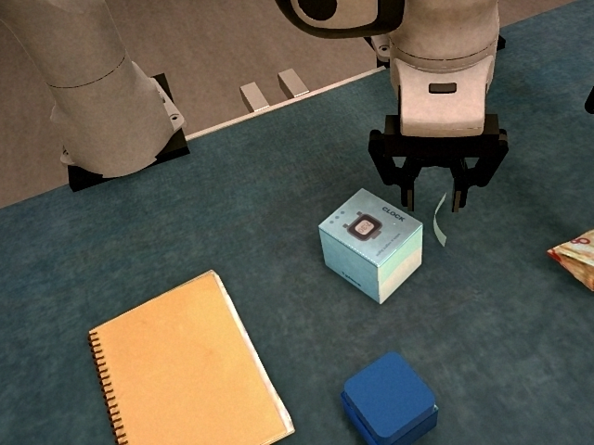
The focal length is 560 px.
Is the light blue box at (x=376, y=265) at less than 30 cm from the camera? True or false?
Answer: false
Is the tan notebook at (x=151, y=359) at less than 30 cm from the camera? True or false?
Answer: false
Is the blue block at (x=385, y=382) at less than 90 cm from the camera? True or false?
Answer: true
Is the spot at (x=167, y=349) at less than 100 cm from the camera? True or false?
Answer: true
Is the spot at (x=309, y=13) at less than 100 cm from the camera? True or false?
Answer: true
Is the spot at (x=259, y=59) at less than 100 cm from the camera? True or false?
Answer: false
What distance is the spot at (x=227, y=78) from the camera at? A rough figure will do.
Answer: 222 cm
Determine whether the spot at (x=423, y=85) is positioned at a distance of less than 21 cm from the camera. True or false?
Answer: false
